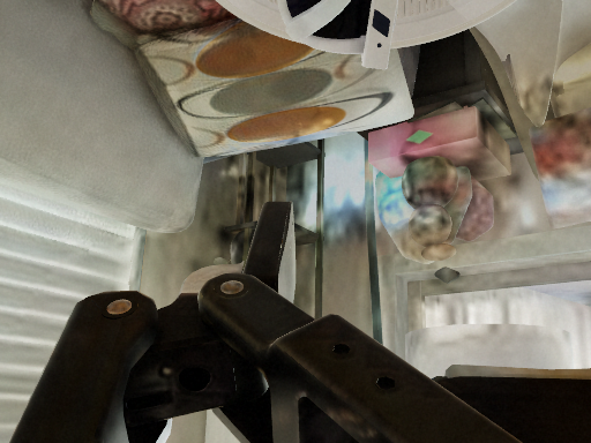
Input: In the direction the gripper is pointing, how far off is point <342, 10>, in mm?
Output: 96 mm
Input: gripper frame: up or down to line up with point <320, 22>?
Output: Up
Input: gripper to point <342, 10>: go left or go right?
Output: Left
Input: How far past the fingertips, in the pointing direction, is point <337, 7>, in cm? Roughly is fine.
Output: 9 cm
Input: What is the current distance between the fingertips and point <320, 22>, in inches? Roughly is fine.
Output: 4 in
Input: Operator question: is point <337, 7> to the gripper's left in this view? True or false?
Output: True
